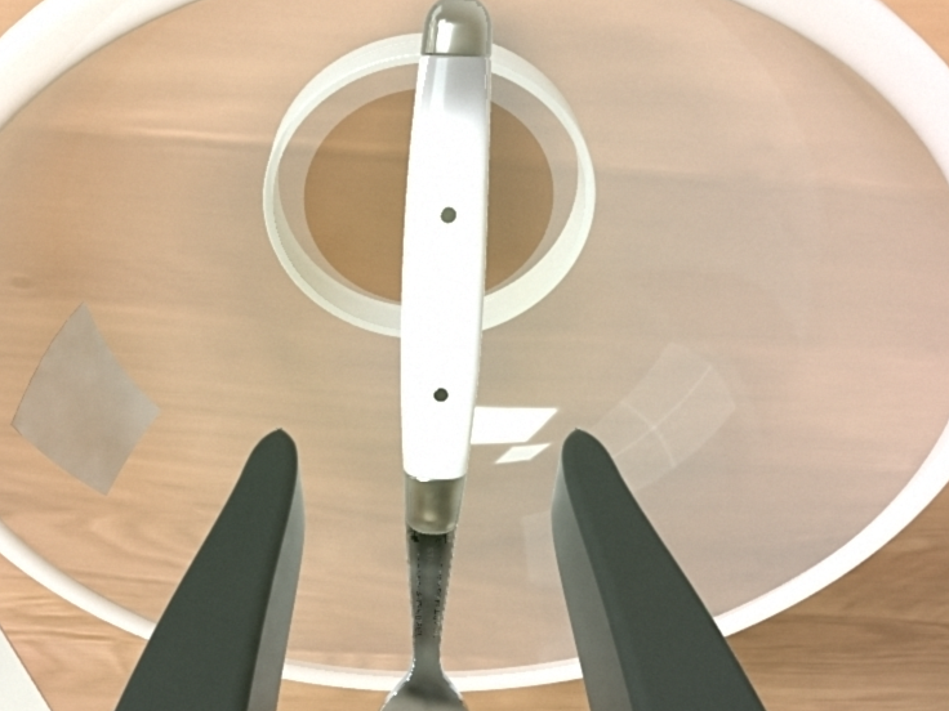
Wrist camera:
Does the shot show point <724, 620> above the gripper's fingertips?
no
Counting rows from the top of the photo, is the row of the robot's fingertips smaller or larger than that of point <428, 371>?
larger
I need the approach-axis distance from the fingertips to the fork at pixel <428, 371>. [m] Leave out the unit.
0.019
